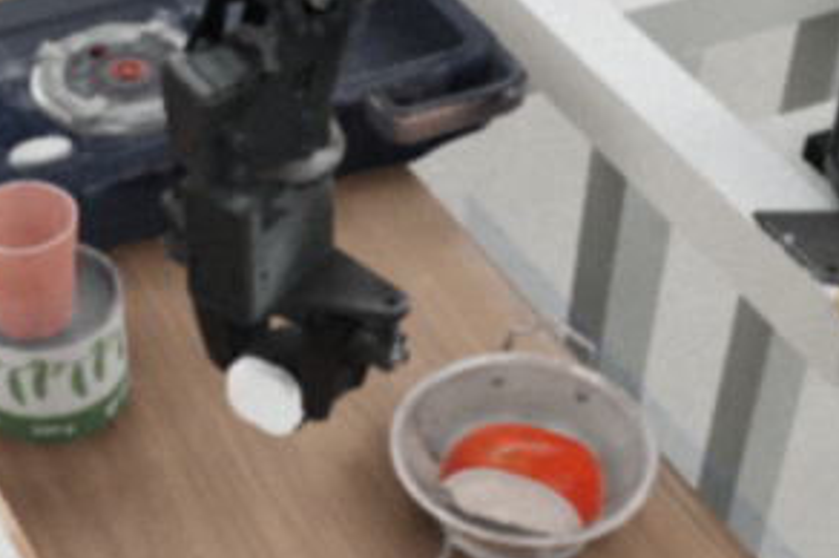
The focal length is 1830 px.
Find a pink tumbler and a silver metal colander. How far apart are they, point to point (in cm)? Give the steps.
Pink tumbler: pixel (7, 243), depth ≈ 72.2 cm
Silver metal colander: pixel (464, 386), depth ≈ 70.9 cm
Offset across the image ≈ 18.7 cm
Depth offset = 72.2 - 70.9 = 1.3 cm
Straight-line distance = √(offset across the image² + depth offset²) = √(18.7² + 1.3²) = 18.7 cm
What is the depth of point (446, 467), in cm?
68.2
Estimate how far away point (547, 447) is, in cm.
67.0
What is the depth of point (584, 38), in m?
0.920
